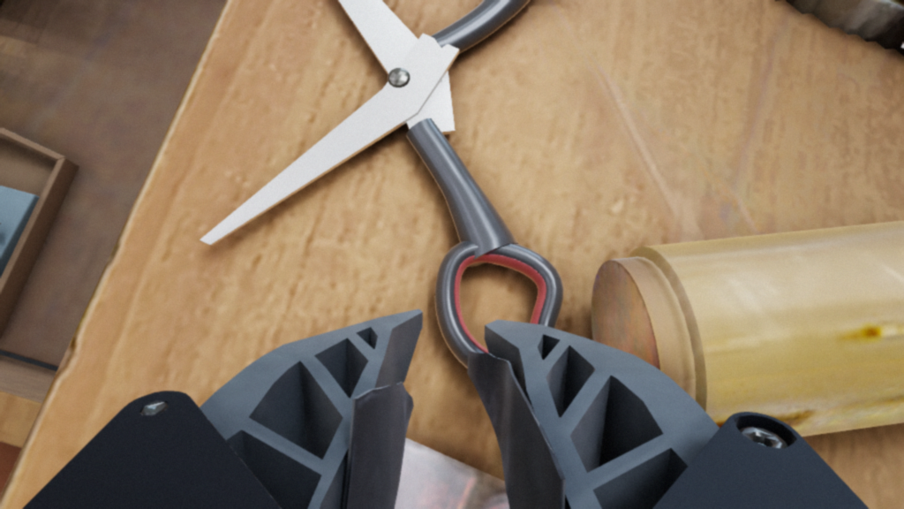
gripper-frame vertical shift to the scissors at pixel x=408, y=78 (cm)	up: 6
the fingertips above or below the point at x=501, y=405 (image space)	above
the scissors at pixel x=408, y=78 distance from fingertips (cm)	8
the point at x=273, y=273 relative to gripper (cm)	left: 5, up: 1, forward: 3
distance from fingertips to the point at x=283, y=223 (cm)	6
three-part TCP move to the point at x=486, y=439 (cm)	right: 1, down: 3, forward: 1
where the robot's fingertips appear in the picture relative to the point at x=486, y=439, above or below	above
